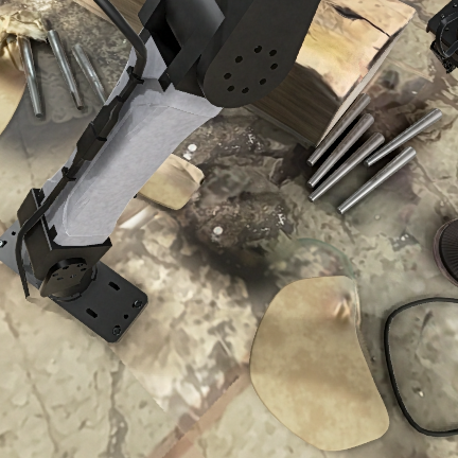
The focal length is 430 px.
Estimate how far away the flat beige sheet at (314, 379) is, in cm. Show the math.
Real size ≈ 19.5 cm
Endpoints: (290, 282), (332, 450)
Size in pixels = √((332 - 290)² + (450 - 282)²) = 173 px
Distance from the camera = focal length × real size / size in pixels = 430 × 19.5 / 173 = 48.5 cm
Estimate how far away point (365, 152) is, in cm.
61.5
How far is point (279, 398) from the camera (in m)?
0.493
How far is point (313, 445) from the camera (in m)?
0.477
